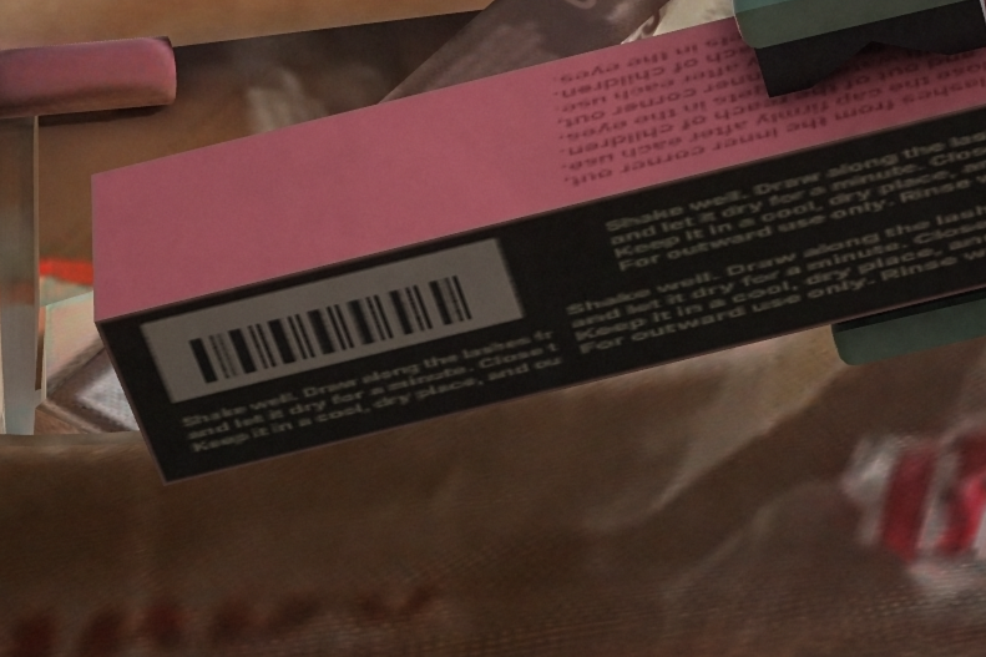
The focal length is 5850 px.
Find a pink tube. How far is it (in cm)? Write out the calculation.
Pixel: (137, 62)
Endpoints: (68, 43), (74, 112)
Apparent size = √((74 - 68)² + (112 - 43)²) = 69 px
Physical size ≈ 1.1 cm
Distance from the camera = focal length · physical size / apparent size = 5850 · 1.1 / 69 = 93.3 cm
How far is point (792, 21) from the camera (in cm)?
53.5
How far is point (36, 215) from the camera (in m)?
0.908
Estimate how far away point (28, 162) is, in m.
0.934
